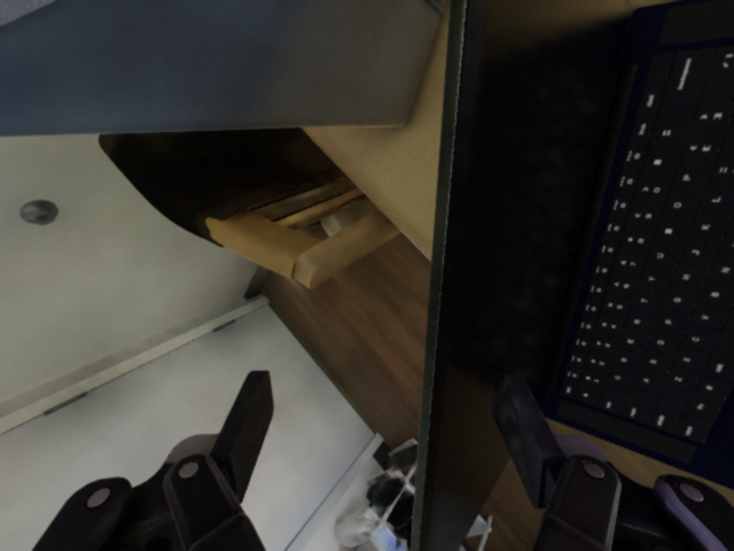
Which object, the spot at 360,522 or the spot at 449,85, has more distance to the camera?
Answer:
The spot at 360,522.
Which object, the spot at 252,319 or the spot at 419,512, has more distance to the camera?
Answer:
The spot at 252,319.
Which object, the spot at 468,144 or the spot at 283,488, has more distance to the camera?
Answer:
The spot at 283,488.
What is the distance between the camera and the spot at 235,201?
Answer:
Approx. 44.5cm.
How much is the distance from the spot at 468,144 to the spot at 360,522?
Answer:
Approx. 145.4cm.
